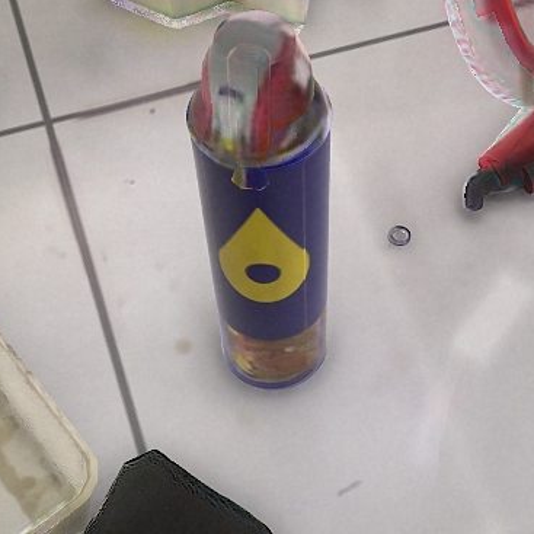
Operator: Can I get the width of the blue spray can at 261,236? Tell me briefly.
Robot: To fit around the blue spray can at 261,236, the fingers should spread 4.7 cm.
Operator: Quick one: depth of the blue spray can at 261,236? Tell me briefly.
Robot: From the viewpoint of this photo, the blue spray can at 261,236 is 36.2 cm away.
